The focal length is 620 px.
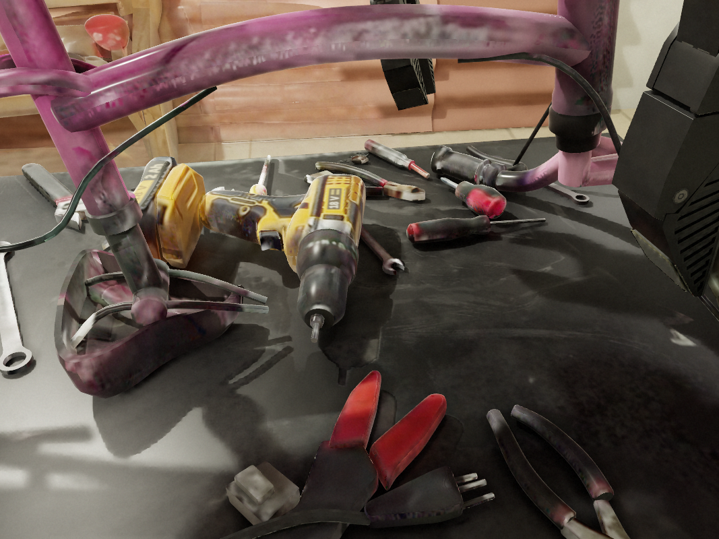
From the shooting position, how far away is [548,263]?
591 millimetres

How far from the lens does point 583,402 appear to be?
0.449 m

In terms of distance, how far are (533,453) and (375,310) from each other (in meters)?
0.183

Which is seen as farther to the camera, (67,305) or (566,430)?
(67,305)

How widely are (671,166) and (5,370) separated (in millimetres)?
485

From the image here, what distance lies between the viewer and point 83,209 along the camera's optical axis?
67.5 cm

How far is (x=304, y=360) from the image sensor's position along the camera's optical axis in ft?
1.609

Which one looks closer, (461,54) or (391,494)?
(391,494)

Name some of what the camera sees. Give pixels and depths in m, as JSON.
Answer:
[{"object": "side cutters", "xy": [416, 194], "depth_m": 0.687}, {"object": "pink bike", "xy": [116, 318], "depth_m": 0.500}, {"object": "black cable", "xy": [352, 517], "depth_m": 0.359}, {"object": "yellow cordless drill", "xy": [321, 234], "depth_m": 0.528}, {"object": "dark grey power plug", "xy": [424, 496], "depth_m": 0.367}, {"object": "red handled wire stripper", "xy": [345, 473], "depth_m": 0.384}]

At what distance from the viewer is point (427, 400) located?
427 millimetres

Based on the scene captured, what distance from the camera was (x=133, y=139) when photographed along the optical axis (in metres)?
0.396

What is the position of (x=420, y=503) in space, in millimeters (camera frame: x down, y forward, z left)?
(137, 363, -36)

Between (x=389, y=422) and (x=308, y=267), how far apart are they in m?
0.148

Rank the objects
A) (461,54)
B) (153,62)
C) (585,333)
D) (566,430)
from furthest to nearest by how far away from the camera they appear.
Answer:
(585,333) → (566,430) → (461,54) → (153,62)

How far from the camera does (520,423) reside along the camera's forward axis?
43.5cm

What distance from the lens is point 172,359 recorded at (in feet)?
1.624

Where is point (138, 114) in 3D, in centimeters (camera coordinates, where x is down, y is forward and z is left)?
(-53.6, 210.9, 76.3)

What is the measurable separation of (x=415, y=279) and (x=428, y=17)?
255 millimetres
